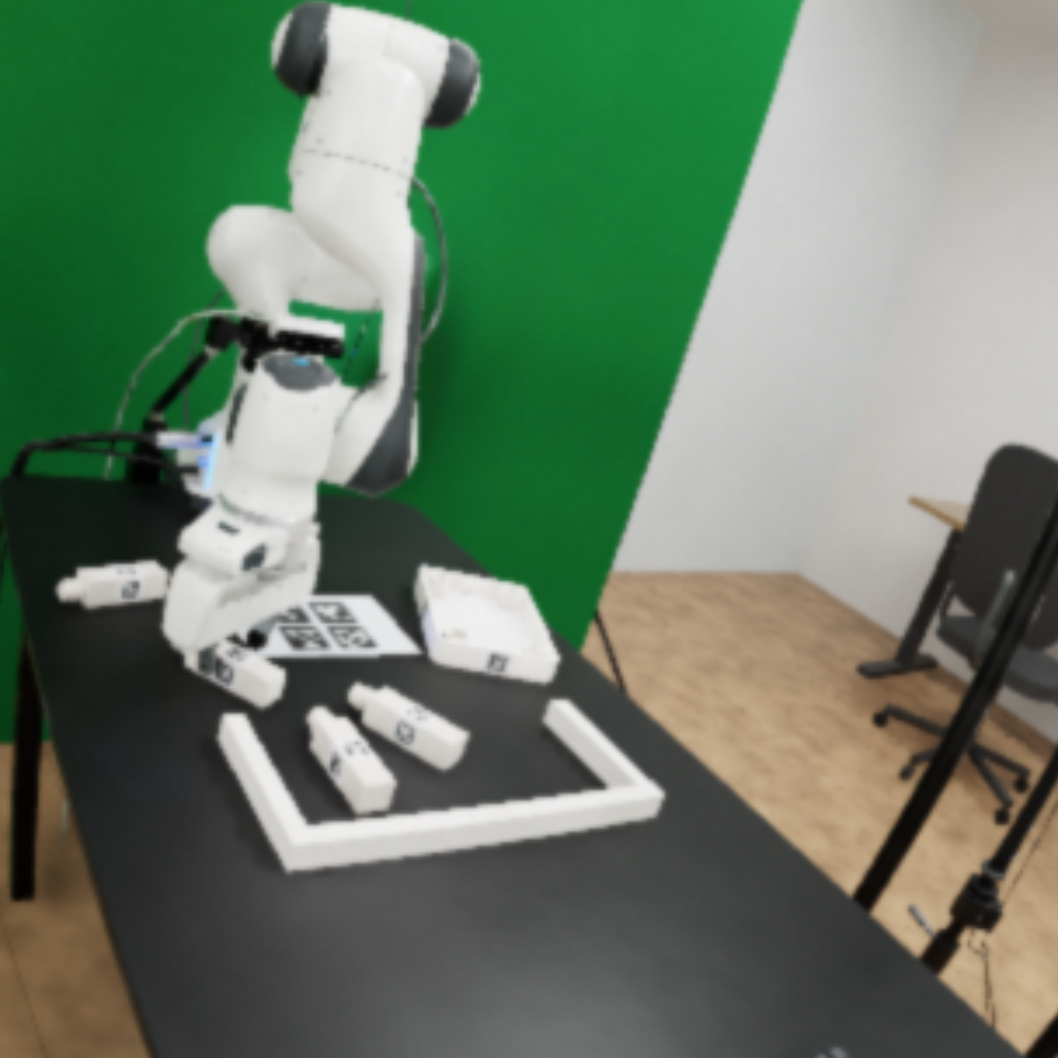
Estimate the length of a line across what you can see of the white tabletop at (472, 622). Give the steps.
Physical size ≈ 16.6 cm
Edge pixels: (417, 612), (549, 638)
Size in the image = √((549 − 417)² + (638 − 612)²) = 135 px
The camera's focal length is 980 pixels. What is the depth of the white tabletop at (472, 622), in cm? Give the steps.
Distance = focal length × physical size / size in the image = 980 × 16.6 / 135 = 120.5 cm
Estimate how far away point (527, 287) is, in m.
2.02
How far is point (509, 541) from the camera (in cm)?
233.5
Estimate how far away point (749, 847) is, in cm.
92.7
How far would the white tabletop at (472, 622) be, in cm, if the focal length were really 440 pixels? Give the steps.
Distance = focal length × physical size / size in the image = 440 × 16.6 / 135 = 54.1 cm
